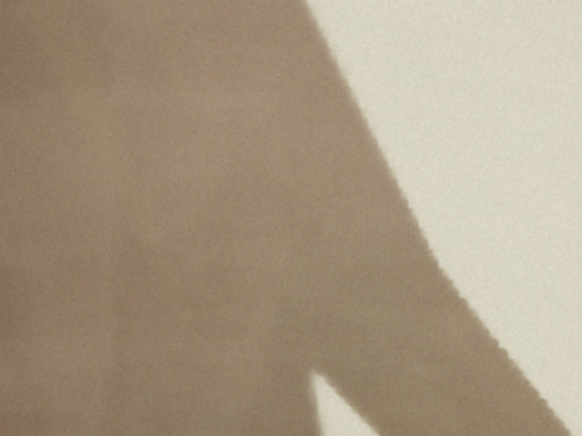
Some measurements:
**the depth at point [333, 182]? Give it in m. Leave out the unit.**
0.099

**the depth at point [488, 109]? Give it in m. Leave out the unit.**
0.097

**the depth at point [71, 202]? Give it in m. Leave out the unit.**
0.102

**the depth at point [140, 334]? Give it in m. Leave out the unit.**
0.103

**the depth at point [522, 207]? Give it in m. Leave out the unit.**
0.098

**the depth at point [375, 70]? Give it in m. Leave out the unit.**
0.097

